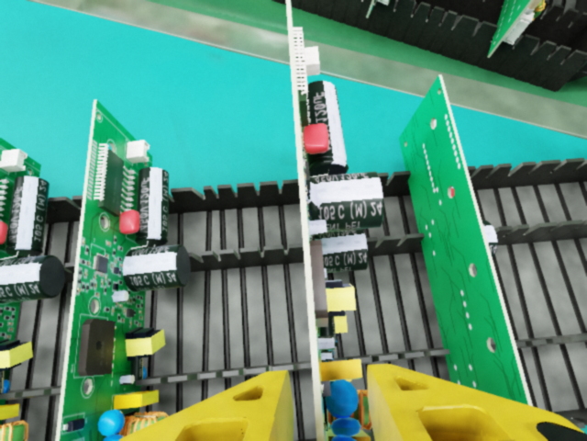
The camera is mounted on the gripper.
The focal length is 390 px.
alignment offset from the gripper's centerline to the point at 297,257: 0.8 cm left and 3.8 cm down
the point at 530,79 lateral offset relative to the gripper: 17.2 cm right
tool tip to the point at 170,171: 20.9 cm
